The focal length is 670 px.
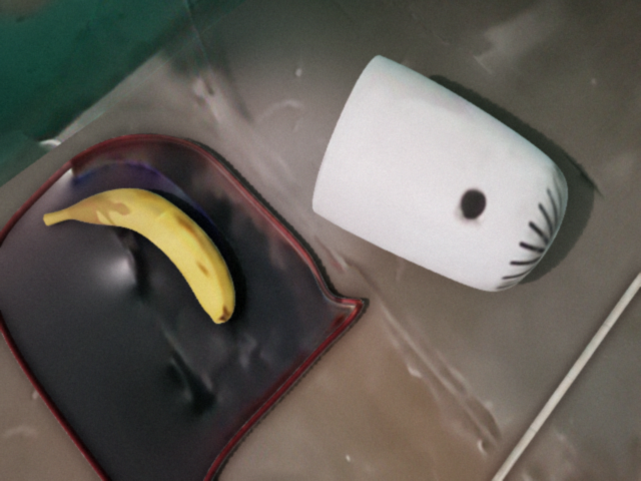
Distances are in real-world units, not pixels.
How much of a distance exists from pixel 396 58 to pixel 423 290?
178 millimetres

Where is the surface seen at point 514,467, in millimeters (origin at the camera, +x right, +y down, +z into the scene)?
(127, 148, 439)

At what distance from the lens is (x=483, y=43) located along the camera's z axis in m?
0.504

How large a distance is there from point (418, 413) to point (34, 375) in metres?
0.278

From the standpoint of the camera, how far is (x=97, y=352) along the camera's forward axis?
488 millimetres

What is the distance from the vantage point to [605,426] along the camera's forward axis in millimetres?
437

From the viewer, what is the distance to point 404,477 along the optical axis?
447 mm

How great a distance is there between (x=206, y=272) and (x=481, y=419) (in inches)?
8.26

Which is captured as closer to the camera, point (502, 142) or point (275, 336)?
point (502, 142)

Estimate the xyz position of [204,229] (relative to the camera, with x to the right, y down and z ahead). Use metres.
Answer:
(-0.086, -0.008, 0.496)

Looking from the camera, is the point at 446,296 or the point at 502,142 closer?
the point at 502,142

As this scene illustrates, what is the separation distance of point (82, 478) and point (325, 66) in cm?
35.2

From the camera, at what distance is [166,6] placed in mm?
496

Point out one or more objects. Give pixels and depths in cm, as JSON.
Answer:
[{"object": "white power cord", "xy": [508, 466], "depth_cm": 43.4}, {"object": "yellow banana", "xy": [186, 252], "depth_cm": 46.4}, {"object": "white tapered cylinder", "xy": [422, 160], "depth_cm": 38.3}]

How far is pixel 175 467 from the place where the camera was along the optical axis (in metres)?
0.462

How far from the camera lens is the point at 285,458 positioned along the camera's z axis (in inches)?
18.14

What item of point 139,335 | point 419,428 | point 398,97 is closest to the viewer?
point 398,97

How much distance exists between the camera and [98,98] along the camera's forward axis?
1.732 ft
